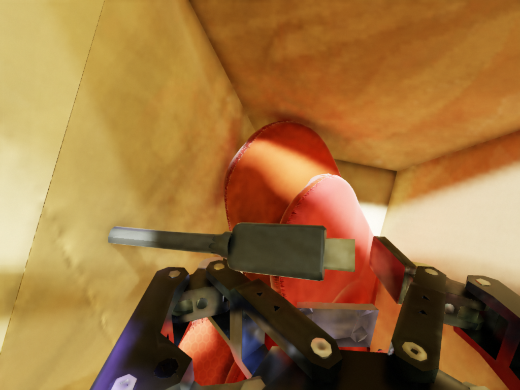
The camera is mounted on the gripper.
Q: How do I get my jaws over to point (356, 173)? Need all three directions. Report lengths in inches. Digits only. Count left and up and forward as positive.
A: -3.1, +0.9, +4.7
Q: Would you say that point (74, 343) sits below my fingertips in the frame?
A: yes
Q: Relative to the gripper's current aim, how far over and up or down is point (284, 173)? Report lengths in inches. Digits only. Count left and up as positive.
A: +0.4, +1.7
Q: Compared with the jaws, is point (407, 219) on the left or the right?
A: right
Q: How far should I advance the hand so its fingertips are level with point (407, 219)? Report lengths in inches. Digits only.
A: 2.1
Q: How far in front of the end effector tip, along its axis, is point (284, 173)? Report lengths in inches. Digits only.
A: 0.8
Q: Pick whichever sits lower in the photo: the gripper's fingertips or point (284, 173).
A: the gripper's fingertips
